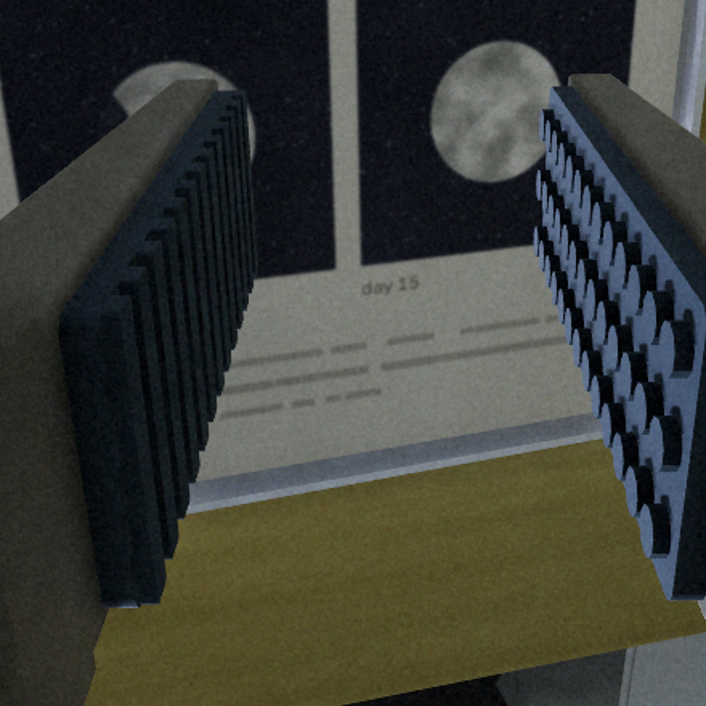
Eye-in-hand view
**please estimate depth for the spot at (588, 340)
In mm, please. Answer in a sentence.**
Measured from the camera, the spot at (588, 340) is 81 millimetres away.

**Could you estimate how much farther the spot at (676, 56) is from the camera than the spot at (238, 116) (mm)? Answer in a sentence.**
Measured from the camera, the spot at (676, 56) sits behind the spot at (238, 116) by 128 millimetres.

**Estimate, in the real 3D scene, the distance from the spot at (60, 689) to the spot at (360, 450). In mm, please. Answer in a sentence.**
Measured in 3D, the distance from the spot at (60, 689) to the spot at (360, 450) is 192 millimetres.

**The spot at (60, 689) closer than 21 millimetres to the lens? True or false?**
False.

